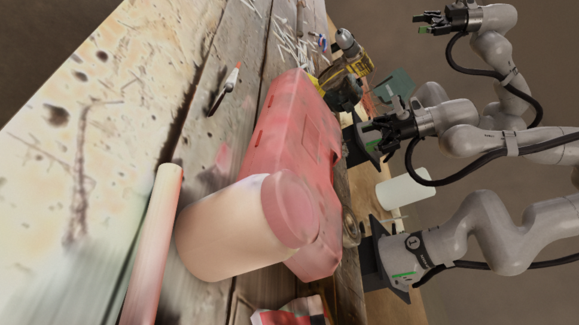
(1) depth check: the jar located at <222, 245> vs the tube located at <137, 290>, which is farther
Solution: the jar
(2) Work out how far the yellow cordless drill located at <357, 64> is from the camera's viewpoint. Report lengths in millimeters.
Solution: 922 mm
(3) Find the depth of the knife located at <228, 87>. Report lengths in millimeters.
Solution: 626 mm
